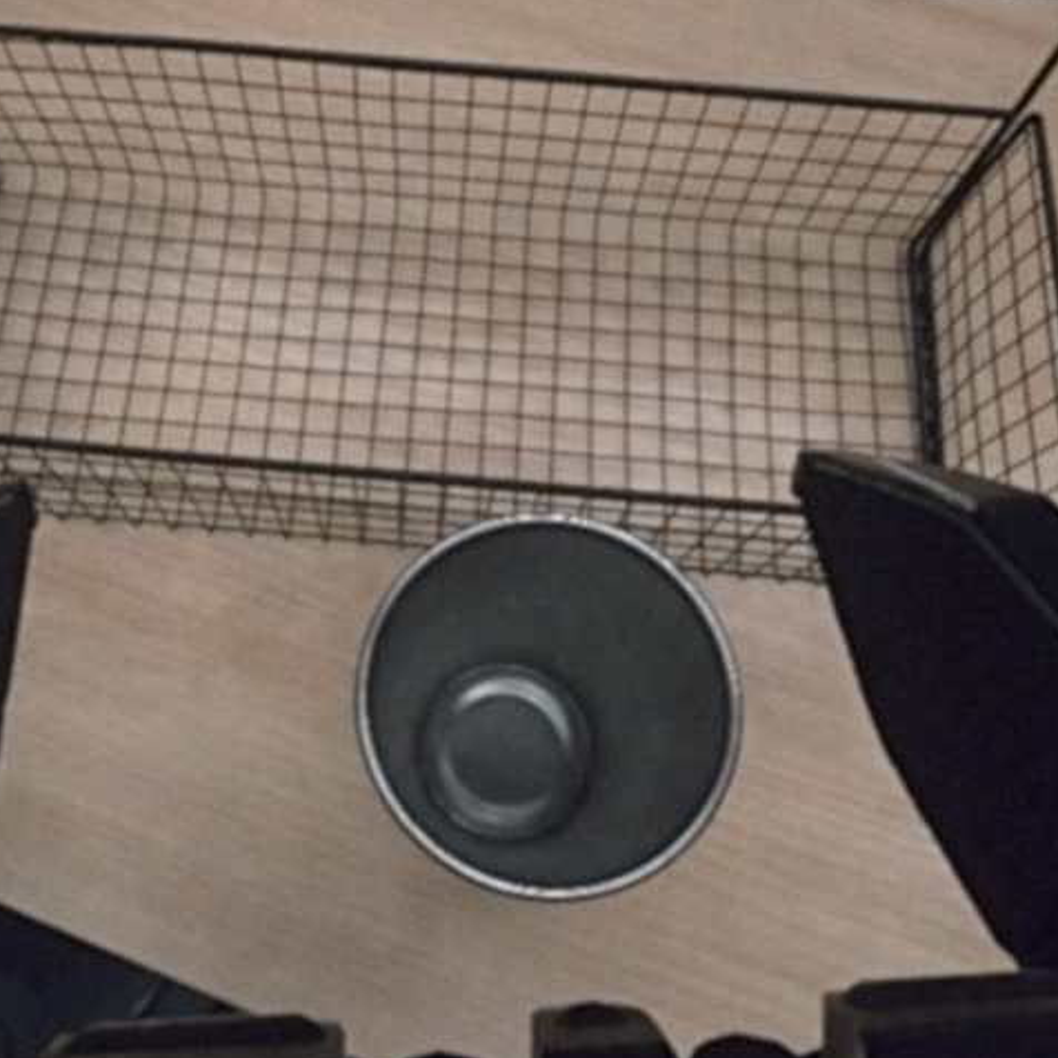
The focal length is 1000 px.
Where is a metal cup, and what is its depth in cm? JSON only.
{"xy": [603, 770], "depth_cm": 30.8}
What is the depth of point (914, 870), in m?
0.315
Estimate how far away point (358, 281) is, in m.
0.377
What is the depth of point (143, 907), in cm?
30.8
